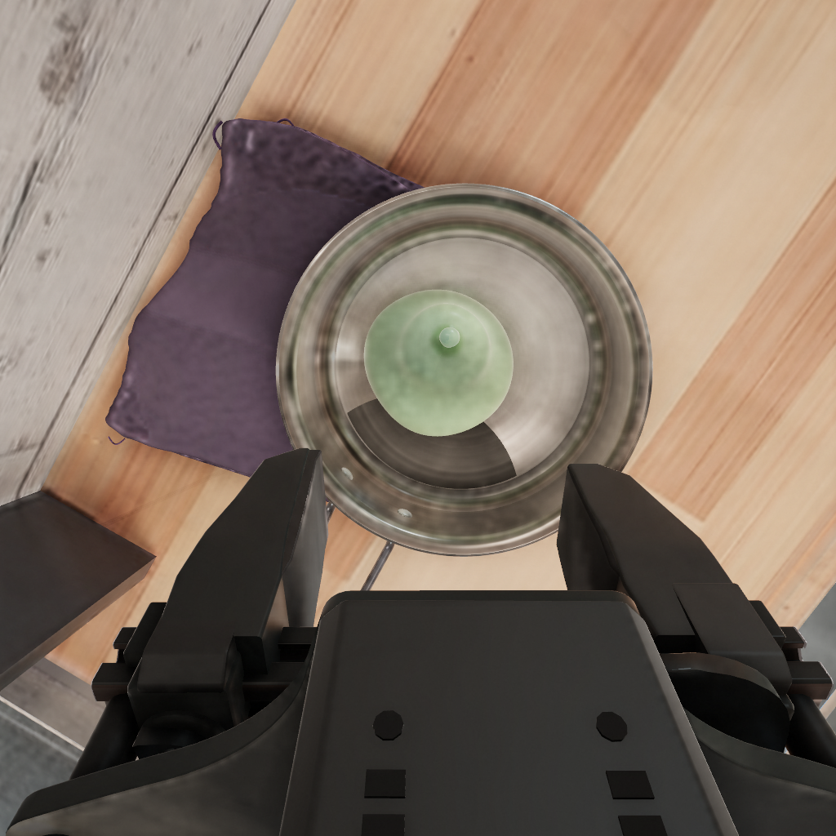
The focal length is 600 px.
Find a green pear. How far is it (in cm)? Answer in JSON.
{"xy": [411, 370], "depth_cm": 14.0}
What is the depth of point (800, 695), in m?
0.08
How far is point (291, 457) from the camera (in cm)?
11.5
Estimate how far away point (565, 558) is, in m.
0.12
